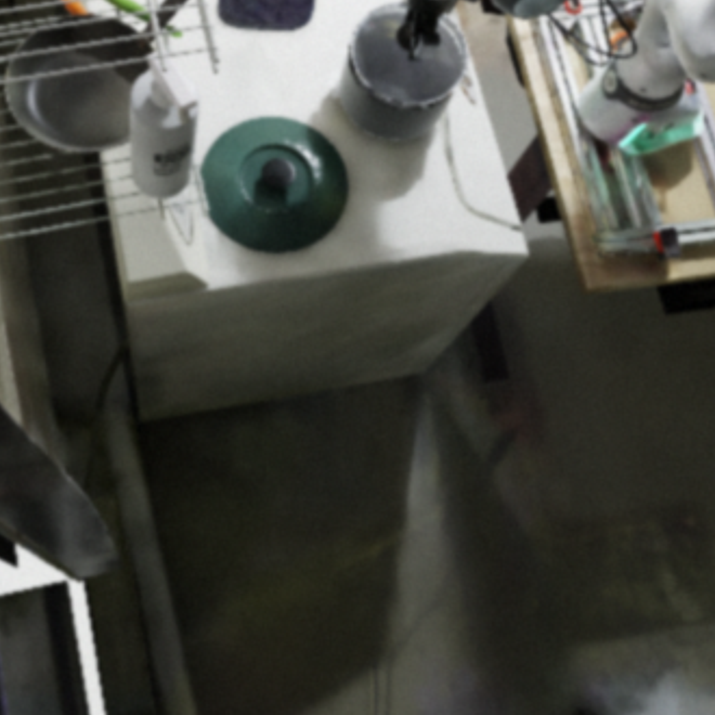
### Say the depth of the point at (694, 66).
about 1.54 metres

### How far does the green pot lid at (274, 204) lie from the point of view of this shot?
about 1.65 metres

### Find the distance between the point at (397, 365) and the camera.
about 2.43 metres

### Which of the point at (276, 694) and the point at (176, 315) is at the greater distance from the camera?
the point at (276, 694)

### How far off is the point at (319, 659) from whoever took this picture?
about 2.37 metres

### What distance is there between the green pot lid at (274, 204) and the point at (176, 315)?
about 0.24 metres

